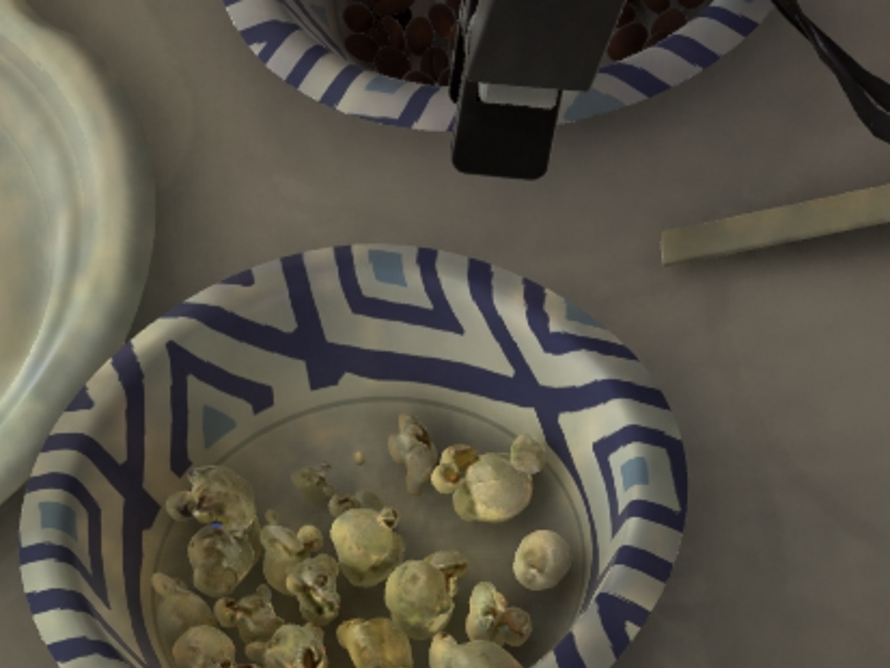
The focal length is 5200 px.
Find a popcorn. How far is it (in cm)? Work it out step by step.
Position in the image: (507, 479)
Edges: (486, 454), (497, 521)
Apparent size = √((497 - 486)² + (521 - 454)²) = 68 px
Real size ≈ 1.6 cm
Distance from the camera = focal length × real size / apparent size = 5200 × 1.6 / 68 = 122.4 cm
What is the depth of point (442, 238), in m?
1.248
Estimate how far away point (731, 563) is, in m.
1.179
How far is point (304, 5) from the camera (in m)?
1.274
